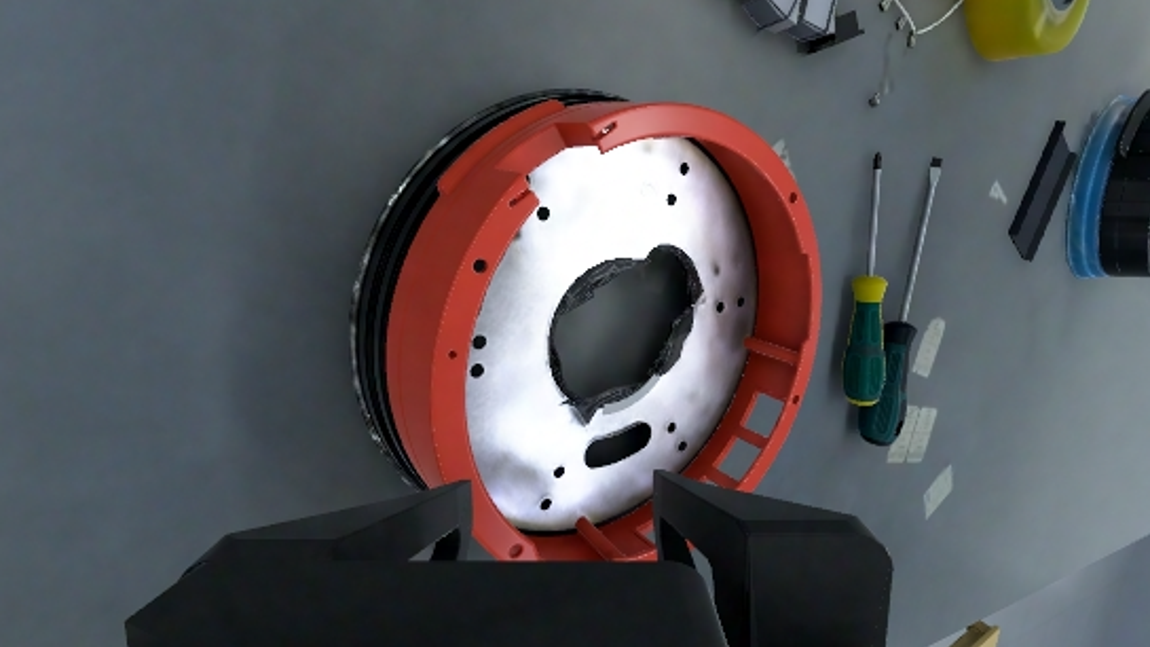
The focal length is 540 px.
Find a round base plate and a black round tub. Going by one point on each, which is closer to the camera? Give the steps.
Round base plate: at (743, 189), depth ≈ 29.8 cm
Black round tub: at (1140, 161), depth ≈ 62.0 cm
Depths: 29.8 < 62.0
Closer to the camera: round base plate
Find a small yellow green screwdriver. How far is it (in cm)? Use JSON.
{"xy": [859, 381], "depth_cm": 43.3}
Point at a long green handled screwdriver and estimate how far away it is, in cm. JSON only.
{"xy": [893, 407], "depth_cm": 45.7}
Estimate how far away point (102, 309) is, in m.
0.188
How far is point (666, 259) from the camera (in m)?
0.326
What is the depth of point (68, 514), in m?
0.194
